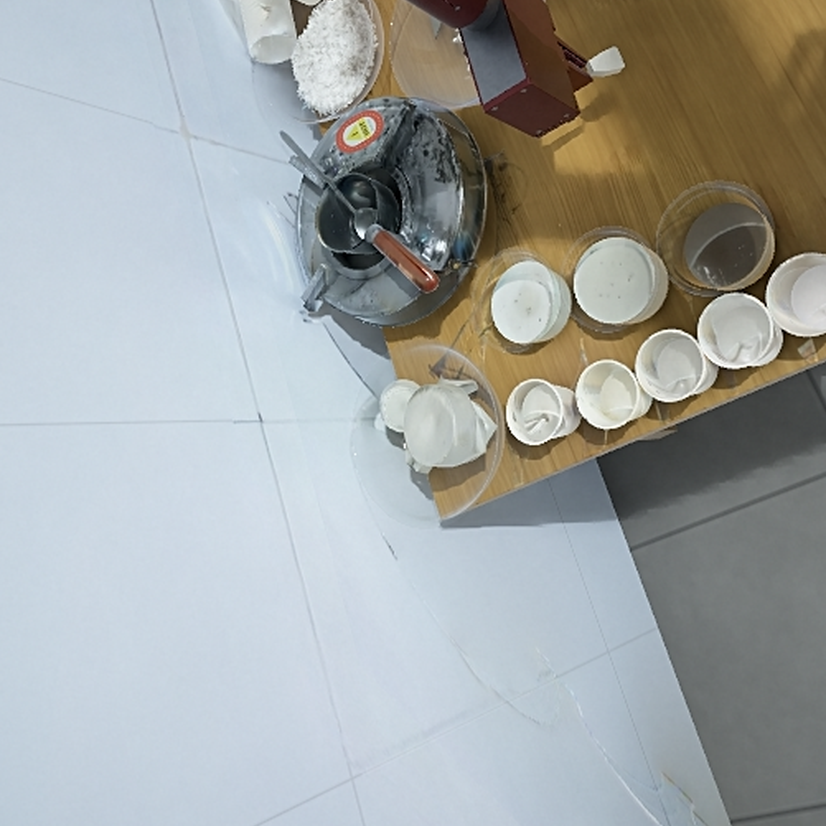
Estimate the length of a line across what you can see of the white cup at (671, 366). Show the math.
True span ≈ 6.5 cm
Edge pixels: (648, 339), (694, 393)
Span in pixels = sqrt((694 - 648)^2 + (393 - 339)^2) = 71 px
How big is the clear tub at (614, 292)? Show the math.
True span ≈ 10.3 cm
Edge pixels: (562, 303), (657, 255)
Span in pixels = sqrt((657 - 562)^2 + (303 - 255)^2) = 106 px
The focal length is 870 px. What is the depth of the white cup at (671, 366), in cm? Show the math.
Distance from the camera = focal length * true span / span in pixels = 870 * 6.5 / 71 = 79.6 cm
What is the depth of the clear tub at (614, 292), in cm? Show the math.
Distance from the camera = focal length * true span / span in pixels = 870 * 10.3 / 106 = 84.5 cm
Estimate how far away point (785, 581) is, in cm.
122.0
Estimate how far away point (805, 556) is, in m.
1.206
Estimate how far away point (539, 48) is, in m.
0.686
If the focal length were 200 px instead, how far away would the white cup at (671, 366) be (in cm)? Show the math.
Distance from the camera = focal length * true span / span in pixels = 200 * 6.5 / 71 = 18.3 cm
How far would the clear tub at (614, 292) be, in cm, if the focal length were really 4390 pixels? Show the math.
Distance from the camera = focal length * true span / span in pixels = 4390 * 10.3 / 106 = 426.6 cm
